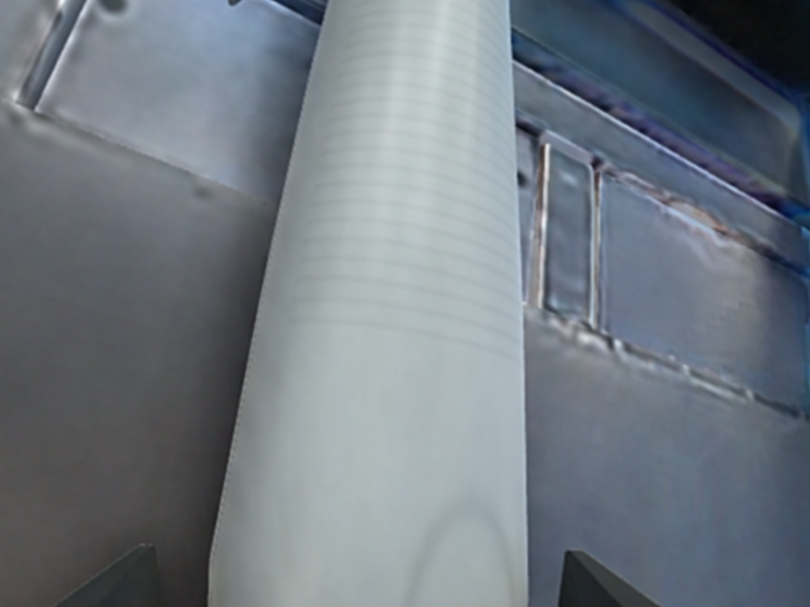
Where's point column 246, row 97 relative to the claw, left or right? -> left
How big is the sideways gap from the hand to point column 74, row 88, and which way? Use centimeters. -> left 6.8
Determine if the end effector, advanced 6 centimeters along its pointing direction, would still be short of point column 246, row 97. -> Yes.
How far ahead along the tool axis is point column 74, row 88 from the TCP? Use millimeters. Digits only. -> 60
